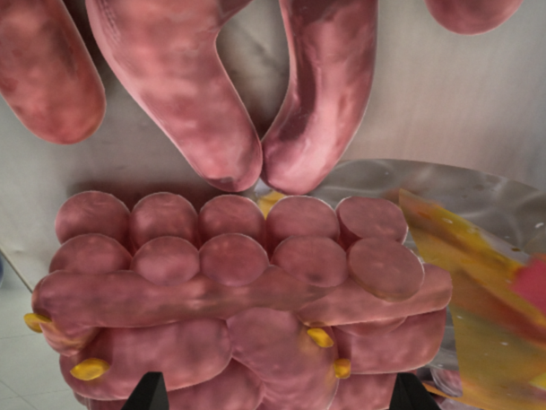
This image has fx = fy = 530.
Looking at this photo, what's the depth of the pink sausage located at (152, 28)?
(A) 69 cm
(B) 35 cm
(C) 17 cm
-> (C) 17 cm
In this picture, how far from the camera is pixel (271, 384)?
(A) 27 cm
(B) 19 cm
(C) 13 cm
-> (A) 27 cm
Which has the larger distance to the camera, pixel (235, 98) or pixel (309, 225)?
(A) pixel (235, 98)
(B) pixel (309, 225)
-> (B) pixel (309, 225)
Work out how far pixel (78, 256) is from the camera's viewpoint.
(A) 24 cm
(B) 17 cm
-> (A) 24 cm
